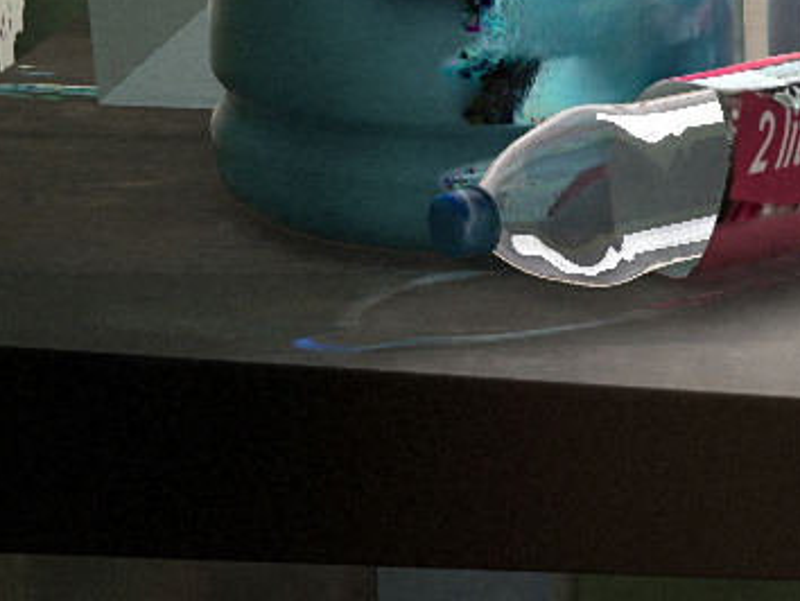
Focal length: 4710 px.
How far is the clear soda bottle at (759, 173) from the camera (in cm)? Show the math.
Real span ≈ 9.3 cm
Opposite edges: (737, 65), (777, 257)
Apparent span = √((777 - 737)² + (257 - 65)²) = 196 px
Distance = focal length × real span / apparent span = 4710 × 9.3 / 196 = 223.5 cm
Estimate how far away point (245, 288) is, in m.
2.231
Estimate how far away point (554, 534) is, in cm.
209.8
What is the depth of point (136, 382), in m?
2.125
